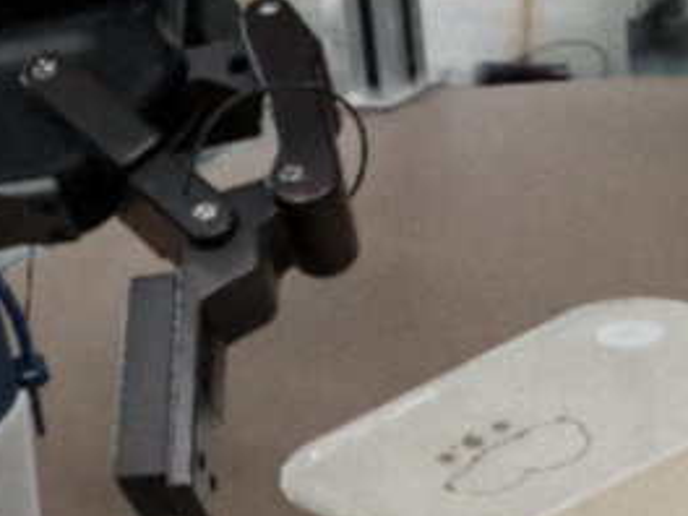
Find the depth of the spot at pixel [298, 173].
30 cm.
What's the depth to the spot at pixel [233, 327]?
30 cm.
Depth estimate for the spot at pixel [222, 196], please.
30 cm.
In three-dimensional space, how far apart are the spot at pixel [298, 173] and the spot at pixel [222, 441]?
26 cm.
